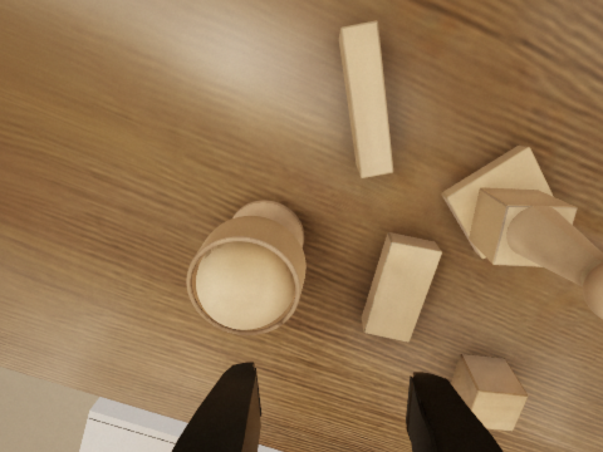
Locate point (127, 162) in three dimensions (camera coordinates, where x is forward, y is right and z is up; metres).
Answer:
(0.190, -0.090, 0.033)

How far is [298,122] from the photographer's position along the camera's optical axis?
17.5 cm

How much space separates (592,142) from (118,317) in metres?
0.28

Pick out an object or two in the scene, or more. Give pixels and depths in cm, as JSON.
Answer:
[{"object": "rectangular wooden block", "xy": [416, 269], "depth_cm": 18.4}, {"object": "wooden goblet", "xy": [258, 229], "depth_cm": 14.5}, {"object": "flat square wooden block", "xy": [462, 204], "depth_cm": 17.4}, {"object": "wooden cube", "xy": [498, 214], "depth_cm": 15.0}, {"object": "wooden ball", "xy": [244, 286], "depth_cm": 13.2}]

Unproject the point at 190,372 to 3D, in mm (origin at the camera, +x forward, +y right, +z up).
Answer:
(239, -73, -97)

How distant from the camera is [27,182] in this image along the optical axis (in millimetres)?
198

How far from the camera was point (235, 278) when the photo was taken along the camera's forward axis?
132 millimetres

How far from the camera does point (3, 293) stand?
225 mm

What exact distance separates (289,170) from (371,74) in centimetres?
6.5

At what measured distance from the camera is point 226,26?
163 mm

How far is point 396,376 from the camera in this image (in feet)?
0.75

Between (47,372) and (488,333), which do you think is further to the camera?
(47,372)

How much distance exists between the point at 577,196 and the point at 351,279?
13.1 centimetres

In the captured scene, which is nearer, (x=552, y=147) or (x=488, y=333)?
(x=552, y=147)

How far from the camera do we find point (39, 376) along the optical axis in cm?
24.8

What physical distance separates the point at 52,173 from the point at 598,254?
24.9cm

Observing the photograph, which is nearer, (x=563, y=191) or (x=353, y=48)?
(x=353, y=48)

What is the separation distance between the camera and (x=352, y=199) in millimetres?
187
